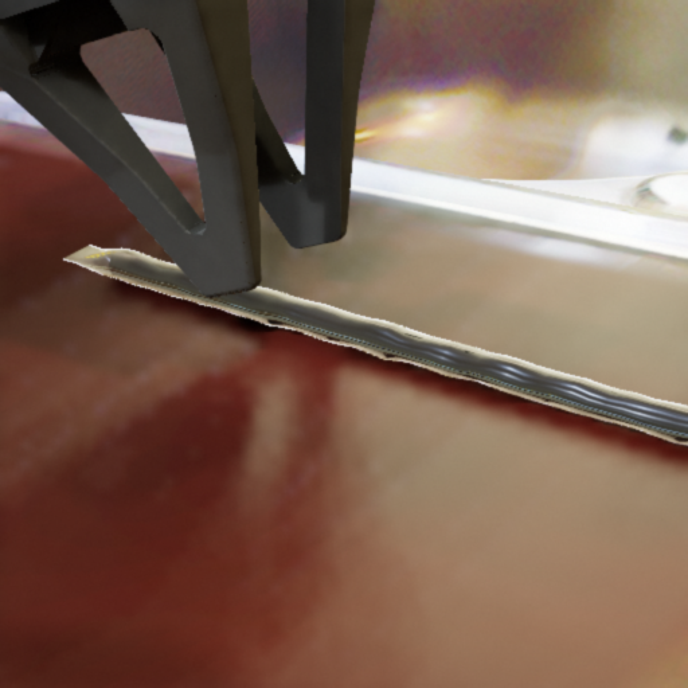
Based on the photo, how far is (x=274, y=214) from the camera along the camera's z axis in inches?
18.82

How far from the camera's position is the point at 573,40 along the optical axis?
108.1 cm

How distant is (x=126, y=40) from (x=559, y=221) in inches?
17.88

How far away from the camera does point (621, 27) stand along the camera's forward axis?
3.502 ft

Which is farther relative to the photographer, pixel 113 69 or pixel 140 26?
pixel 113 69

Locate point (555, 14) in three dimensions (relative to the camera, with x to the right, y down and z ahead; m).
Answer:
(0.108, -0.168, 1.081)

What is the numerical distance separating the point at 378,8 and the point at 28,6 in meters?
0.701

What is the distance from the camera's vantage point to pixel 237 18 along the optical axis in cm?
41.8

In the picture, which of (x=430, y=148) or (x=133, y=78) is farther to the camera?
(x=430, y=148)

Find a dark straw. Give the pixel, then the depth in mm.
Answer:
(598,397), 422 mm

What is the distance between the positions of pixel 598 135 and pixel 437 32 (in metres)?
0.102

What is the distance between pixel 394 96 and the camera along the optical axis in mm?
1127

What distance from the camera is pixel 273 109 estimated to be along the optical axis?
3.511 ft

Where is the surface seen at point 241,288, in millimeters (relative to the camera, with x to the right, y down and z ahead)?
(-22, -12, 446)

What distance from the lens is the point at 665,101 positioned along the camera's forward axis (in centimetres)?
106.9

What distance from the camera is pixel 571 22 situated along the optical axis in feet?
3.538

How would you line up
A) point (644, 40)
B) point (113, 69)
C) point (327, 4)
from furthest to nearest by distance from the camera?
point (644, 40), point (113, 69), point (327, 4)

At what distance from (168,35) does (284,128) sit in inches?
26.29
